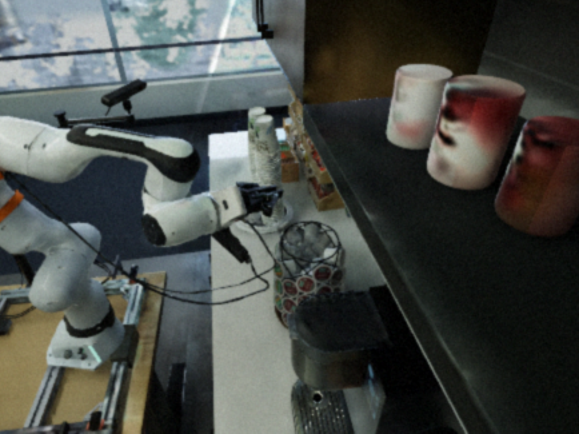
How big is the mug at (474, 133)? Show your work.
Real size ≈ 14.1 cm
Edges: (460, 189), (489, 76)
Size in pixels = √((489 − 460)² + (189 − 76)²) = 117 px
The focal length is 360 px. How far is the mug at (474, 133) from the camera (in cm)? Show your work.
Depth = focal length × real size / size in pixels = 360 × 14.1 / 117 = 43.4 cm
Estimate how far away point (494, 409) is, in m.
0.25
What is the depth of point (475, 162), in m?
0.43
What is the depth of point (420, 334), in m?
0.33
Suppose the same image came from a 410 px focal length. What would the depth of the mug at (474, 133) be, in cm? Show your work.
Depth = focal length × real size / size in pixels = 410 × 14.1 / 117 = 49.4 cm
